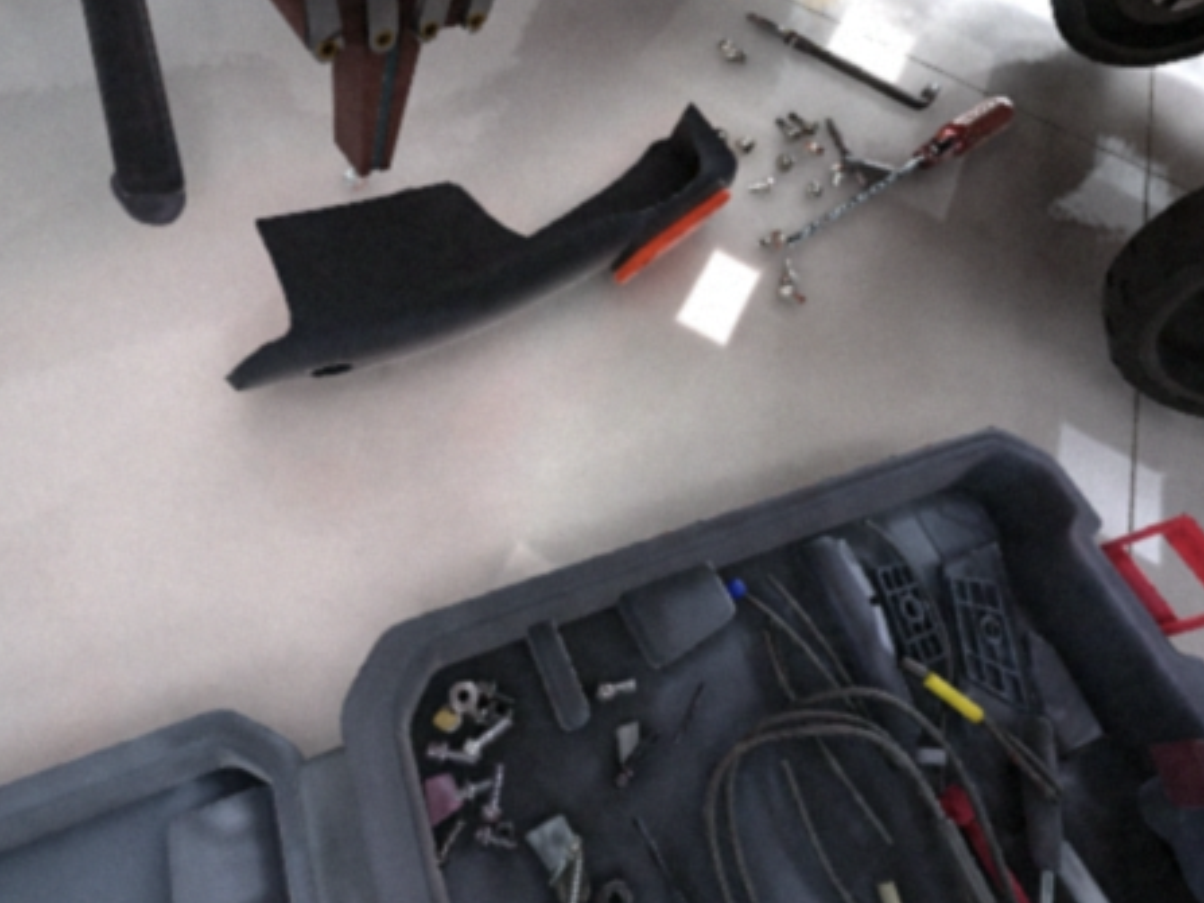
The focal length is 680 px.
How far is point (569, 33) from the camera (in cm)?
49.8
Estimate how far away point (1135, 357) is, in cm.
36.8
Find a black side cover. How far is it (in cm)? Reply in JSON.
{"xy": [354, 319], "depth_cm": 27.3}
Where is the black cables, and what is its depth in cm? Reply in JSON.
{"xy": [962, 872], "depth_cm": 22.9}
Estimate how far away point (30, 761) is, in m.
0.23
